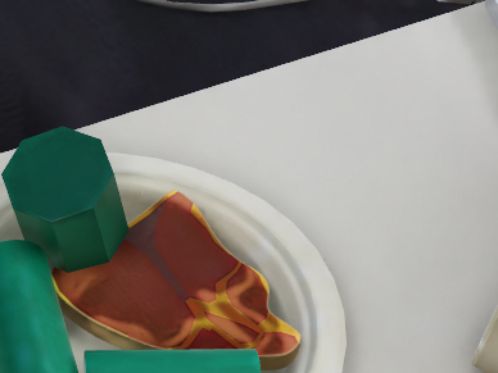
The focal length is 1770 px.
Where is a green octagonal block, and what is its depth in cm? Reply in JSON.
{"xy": [58, 209], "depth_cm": 61.8}
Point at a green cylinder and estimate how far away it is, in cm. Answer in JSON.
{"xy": [13, 300], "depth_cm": 61.3}
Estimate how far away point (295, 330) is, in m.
0.632
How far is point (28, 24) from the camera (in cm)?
176.7
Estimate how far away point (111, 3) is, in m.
1.794
